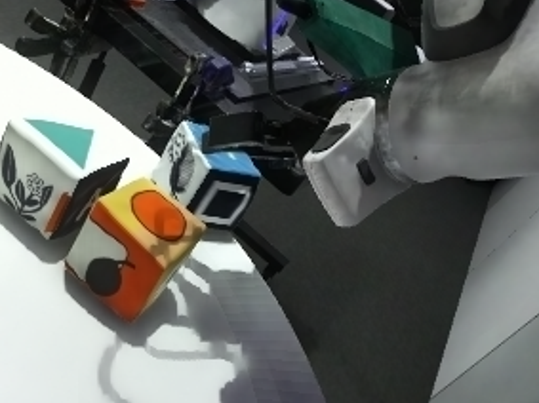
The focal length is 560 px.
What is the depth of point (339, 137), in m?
0.397
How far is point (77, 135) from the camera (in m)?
0.481
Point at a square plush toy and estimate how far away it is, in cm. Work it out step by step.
Position in the image: (136, 219)
Opposite edges: (92, 292), (169, 196)
Apparent size = √((169 − 92)² + (292 − 196)²) = 123 px
Physical size ≈ 10.3 cm
Distance from the camera = focal length × physical size ÷ apparent size = 560 × 10.3 ÷ 123 = 46.9 cm
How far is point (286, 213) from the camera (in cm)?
242.9
